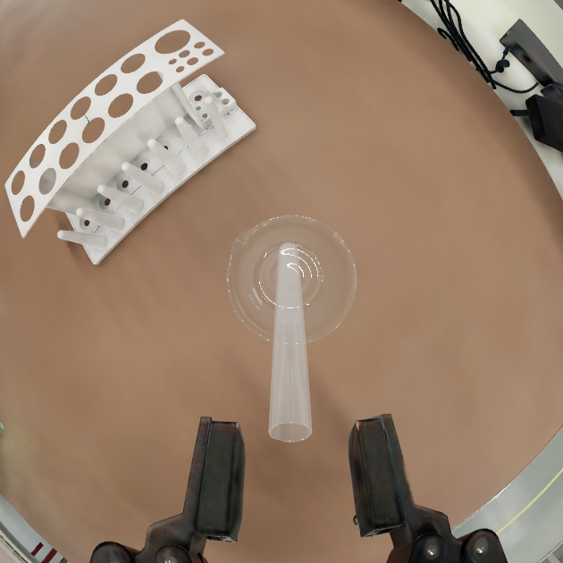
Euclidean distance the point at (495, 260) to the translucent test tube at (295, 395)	0.293 meters
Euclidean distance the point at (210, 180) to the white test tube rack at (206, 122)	0.062 meters
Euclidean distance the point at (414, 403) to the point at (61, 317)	0.420 meters
